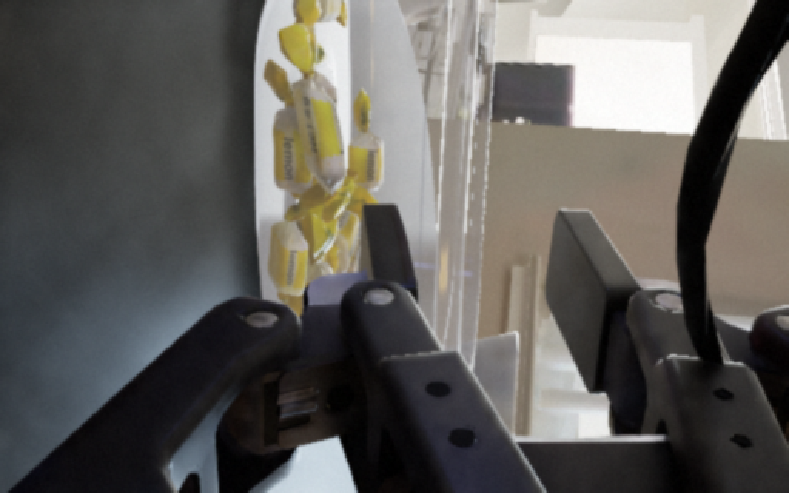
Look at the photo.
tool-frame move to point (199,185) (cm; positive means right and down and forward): [-6, -1, 2]
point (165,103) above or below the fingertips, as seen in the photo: above
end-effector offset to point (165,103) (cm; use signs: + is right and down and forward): [-6, -3, 1]
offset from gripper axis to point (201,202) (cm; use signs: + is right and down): [-6, 0]
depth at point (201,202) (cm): 18
